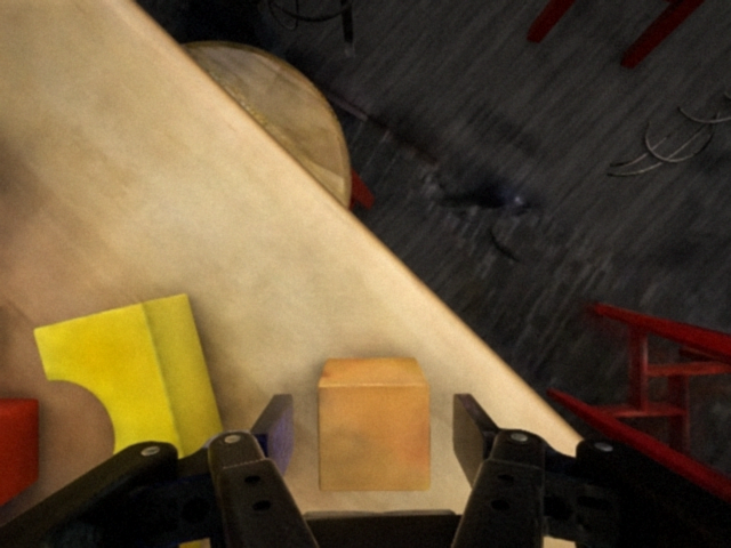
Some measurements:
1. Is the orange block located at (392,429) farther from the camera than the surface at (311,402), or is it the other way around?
the surface at (311,402)
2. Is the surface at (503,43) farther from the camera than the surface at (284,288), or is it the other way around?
the surface at (503,43)
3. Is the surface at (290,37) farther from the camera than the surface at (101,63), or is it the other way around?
the surface at (290,37)
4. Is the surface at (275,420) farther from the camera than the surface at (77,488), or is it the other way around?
the surface at (275,420)
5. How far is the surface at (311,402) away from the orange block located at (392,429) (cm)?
4.8cm
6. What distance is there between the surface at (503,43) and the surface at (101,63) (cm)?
120.1cm
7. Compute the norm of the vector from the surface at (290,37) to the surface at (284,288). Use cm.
117.0cm
